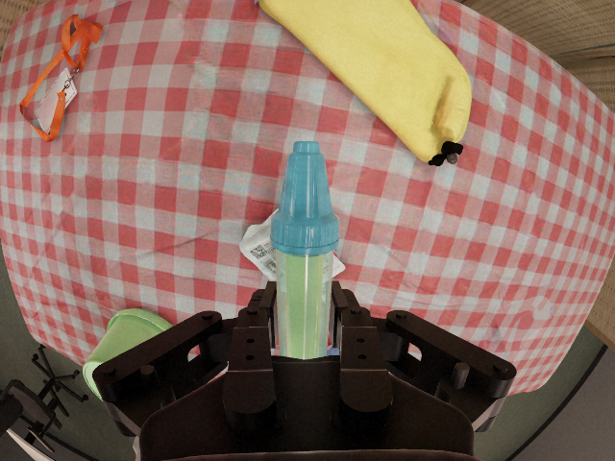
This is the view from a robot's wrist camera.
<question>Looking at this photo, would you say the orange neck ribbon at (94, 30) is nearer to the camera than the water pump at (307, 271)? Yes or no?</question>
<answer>No.</answer>
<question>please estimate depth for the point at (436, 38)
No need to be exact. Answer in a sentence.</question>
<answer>It's 24 cm away.</answer>
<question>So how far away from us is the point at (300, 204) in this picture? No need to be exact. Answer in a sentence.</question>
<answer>It's 11 cm away.</answer>
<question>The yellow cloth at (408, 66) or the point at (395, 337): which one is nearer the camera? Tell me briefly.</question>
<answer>Should be the point at (395, 337).</answer>
